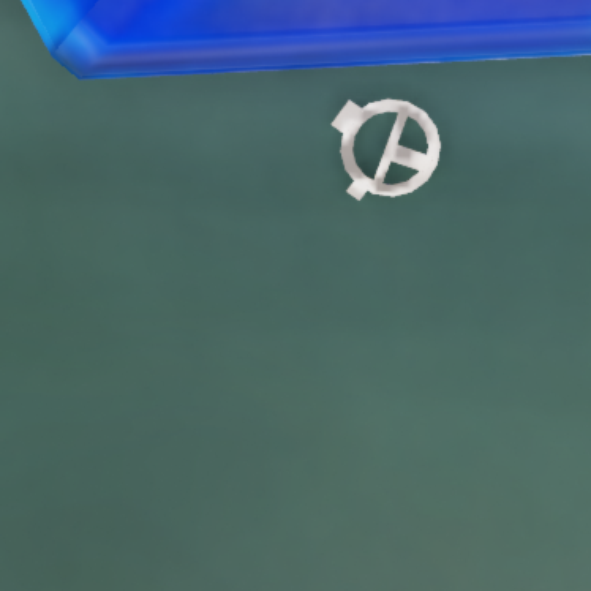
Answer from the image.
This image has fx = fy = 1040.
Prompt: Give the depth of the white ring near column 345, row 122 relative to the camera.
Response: 17.0 cm.

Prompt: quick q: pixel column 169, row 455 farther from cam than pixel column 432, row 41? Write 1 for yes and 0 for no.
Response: 1

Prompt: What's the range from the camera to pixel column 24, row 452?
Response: 19.9 cm.

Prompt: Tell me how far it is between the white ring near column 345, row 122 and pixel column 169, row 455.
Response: 7.1 cm.

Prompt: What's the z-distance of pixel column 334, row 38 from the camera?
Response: 12.4 cm.

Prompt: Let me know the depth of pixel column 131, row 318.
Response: 18.7 cm.

